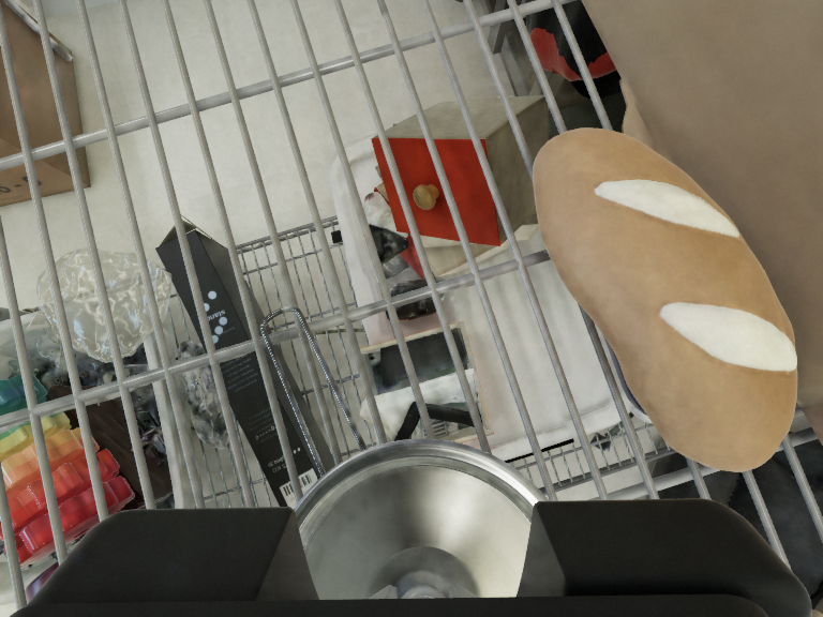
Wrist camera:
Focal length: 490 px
the toy bread loaf at column 602, row 186 depth along approach from the gripper tips - 7.1 centimetres
the toy bread loaf at column 602, row 186 sideways distance from gripper - 6.4 centimetres to the right
Wrist camera up/down from the tool axis toward the toy bread loaf at column 602, row 186 - Up
